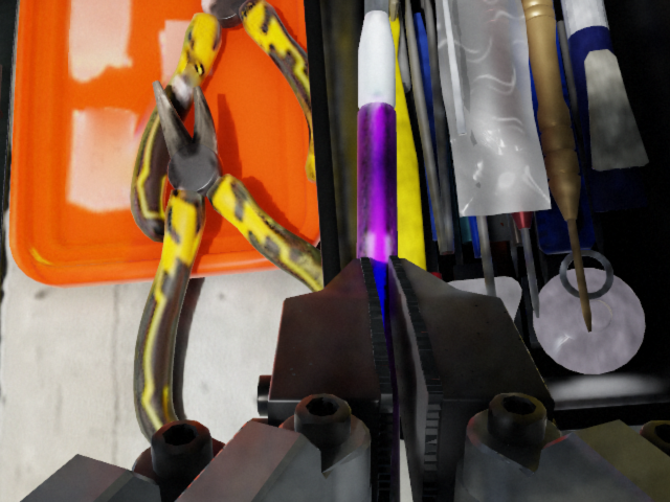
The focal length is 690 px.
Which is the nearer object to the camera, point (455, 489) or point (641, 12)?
point (455, 489)

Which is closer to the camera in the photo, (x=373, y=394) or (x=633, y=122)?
(x=373, y=394)

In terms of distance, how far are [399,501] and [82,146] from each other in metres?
0.20

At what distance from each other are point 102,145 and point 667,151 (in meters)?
0.20

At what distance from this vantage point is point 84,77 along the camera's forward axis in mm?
272

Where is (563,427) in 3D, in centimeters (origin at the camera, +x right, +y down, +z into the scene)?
(5.4, 4.2, 16.4)

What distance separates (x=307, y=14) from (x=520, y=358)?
0.480ft

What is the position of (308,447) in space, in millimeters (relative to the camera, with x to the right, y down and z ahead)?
(-2, 16, 55)

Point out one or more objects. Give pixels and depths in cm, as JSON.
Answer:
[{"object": "yellow black pliers", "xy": [154, 340], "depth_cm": 22.5}, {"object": "gold precision screwdriver", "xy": [562, 137], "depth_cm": 21.6}, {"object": "thin grey metal rod", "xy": [484, 233], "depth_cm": 21.4}]

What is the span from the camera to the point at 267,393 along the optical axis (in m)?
0.09

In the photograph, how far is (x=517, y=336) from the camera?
87mm

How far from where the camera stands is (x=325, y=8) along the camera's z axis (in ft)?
0.68

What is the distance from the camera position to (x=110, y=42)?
0.903ft

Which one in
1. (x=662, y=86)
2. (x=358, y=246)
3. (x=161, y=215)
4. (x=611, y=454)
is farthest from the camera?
(x=161, y=215)

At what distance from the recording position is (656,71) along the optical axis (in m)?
0.21

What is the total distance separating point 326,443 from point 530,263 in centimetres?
16.0

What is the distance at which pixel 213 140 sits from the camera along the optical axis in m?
0.23

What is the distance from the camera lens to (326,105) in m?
0.19
